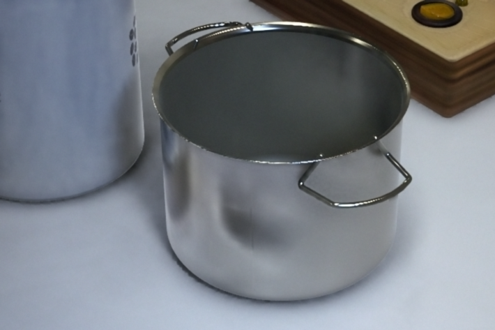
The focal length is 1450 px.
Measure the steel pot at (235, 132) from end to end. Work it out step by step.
Physical size ≈ 8.7 cm
Opposite edges: (162, 162), (400, 158)
Size in the image = √((400 − 162)² + (162 − 158)²) = 238 px
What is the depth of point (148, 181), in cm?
59.8
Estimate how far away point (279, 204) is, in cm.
50.8
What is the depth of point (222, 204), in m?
0.514
